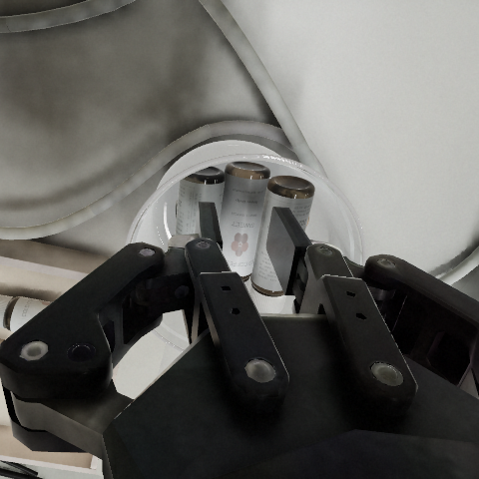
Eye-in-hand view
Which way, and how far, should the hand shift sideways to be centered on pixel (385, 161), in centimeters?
Should be 9.8 centimeters right.
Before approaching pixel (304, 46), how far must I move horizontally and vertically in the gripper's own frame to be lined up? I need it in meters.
You'd move 0.041 meters right and 0.069 meters up.
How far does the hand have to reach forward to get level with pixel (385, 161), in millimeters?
Estimated 71 millimeters.
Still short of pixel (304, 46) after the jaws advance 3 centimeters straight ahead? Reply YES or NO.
YES
